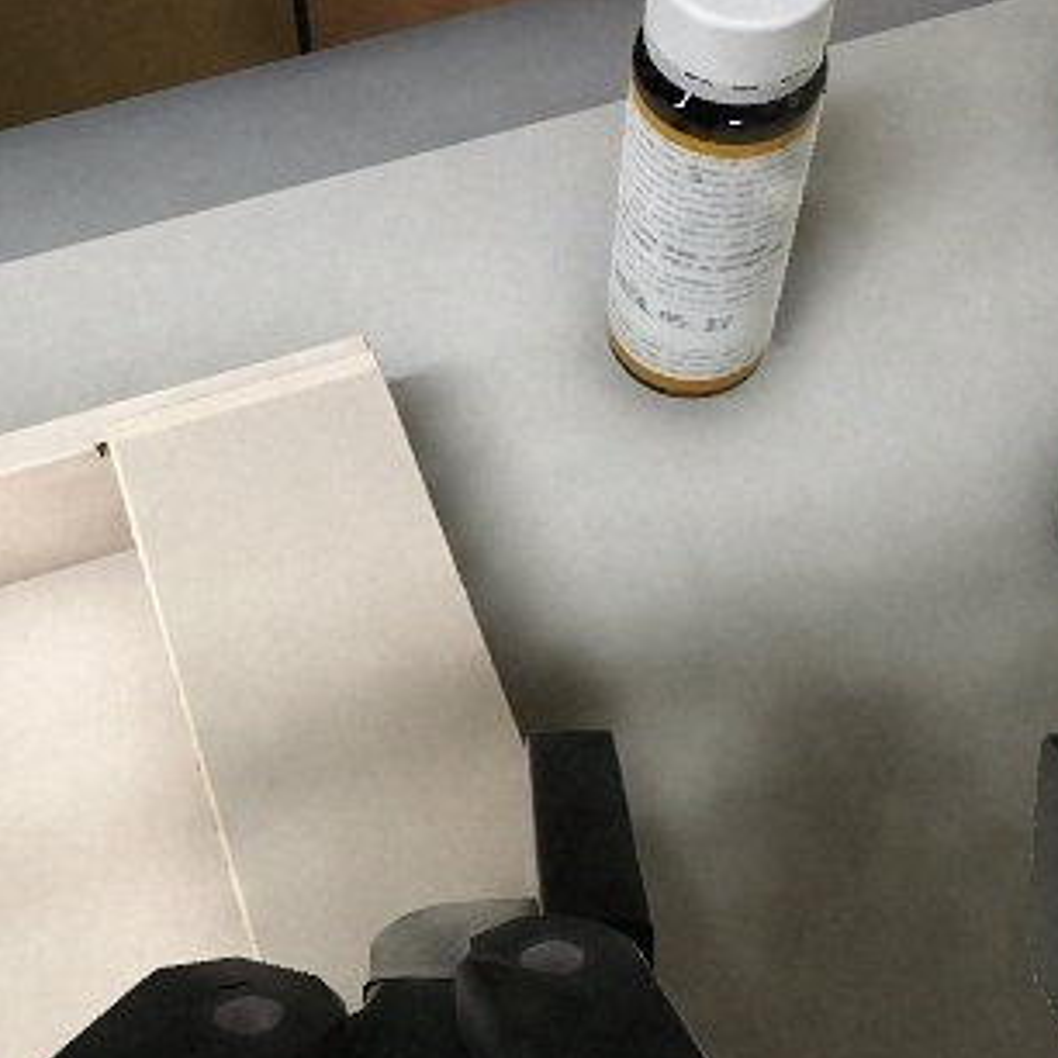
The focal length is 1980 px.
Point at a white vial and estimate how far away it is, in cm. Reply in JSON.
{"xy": [689, 164], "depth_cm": 24.0}
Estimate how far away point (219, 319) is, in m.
0.292
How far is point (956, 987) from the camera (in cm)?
23.9
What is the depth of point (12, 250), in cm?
30.0
